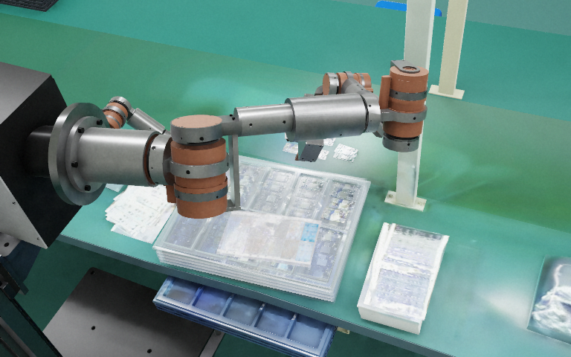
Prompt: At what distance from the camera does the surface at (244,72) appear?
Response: 2.02m

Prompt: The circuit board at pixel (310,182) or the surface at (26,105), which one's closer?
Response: The surface at (26,105)

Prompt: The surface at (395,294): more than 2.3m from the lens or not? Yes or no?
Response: No

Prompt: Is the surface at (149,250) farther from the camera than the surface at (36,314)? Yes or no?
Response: No

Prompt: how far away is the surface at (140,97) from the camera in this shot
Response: 1.99m

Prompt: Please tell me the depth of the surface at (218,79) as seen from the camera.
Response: 2.01m

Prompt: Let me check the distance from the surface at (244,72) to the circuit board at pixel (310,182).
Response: 0.60m

